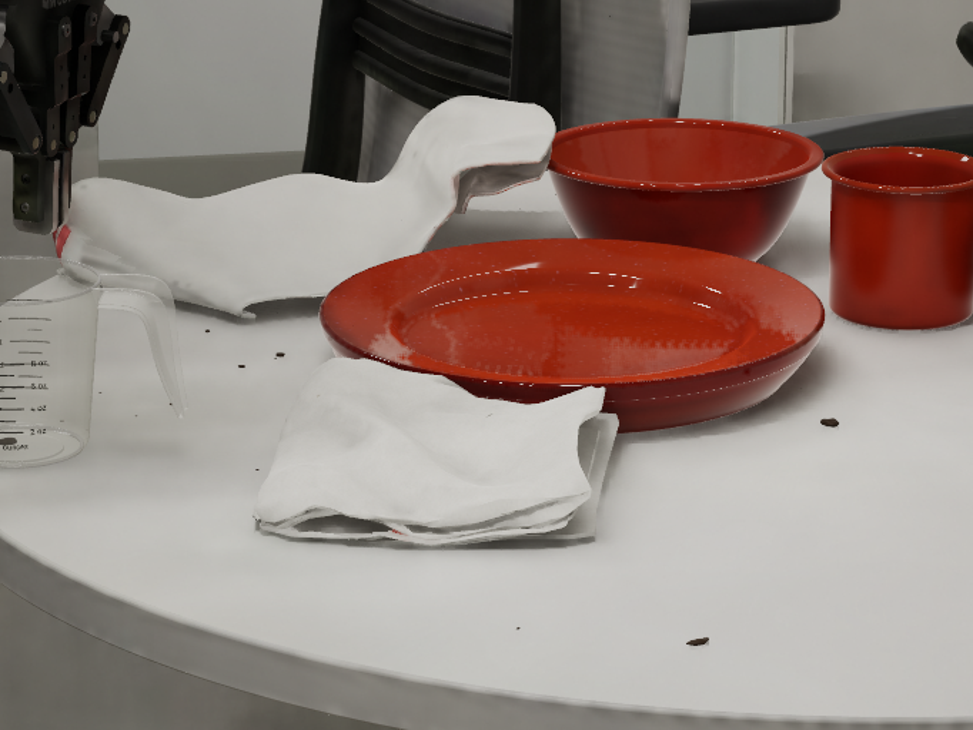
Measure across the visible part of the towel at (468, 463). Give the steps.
Real size ≈ 15.6 cm
Edges: (278, 441), (603, 480)
Apparent size = √((603 - 278)² + (480 - 441)²) = 327 px
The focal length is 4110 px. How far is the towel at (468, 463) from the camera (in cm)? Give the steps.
Depth = focal length · real size / apparent size = 4110 · 15.6 / 327 = 196.1 cm
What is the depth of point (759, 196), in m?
2.292
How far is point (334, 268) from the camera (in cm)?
225.1
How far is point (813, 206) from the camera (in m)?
2.474
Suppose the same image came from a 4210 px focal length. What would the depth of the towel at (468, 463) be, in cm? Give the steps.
Depth = focal length · real size / apparent size = 4210 · 15.6 / 327 = 200.8 cm
